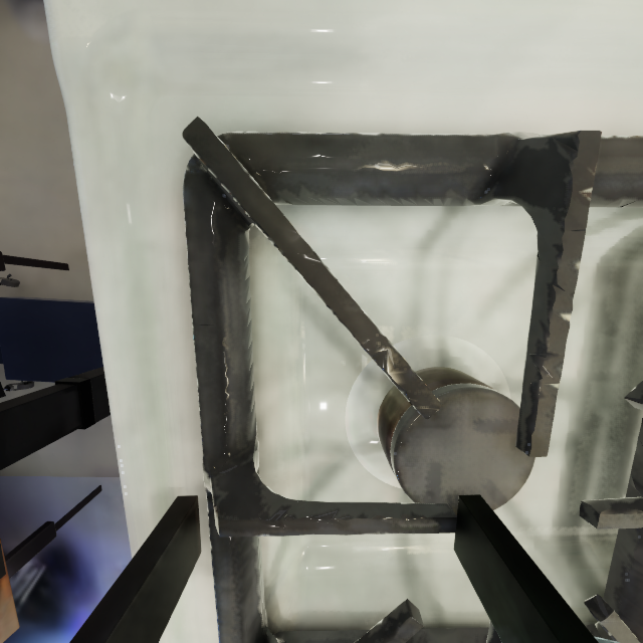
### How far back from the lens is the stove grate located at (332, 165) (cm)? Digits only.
6.8

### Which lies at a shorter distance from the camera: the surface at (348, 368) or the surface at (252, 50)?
surface at (252, 50)

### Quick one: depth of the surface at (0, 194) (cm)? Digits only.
93.4

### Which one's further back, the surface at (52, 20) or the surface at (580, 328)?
surface at (580, 328)

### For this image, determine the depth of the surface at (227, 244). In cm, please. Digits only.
7.2

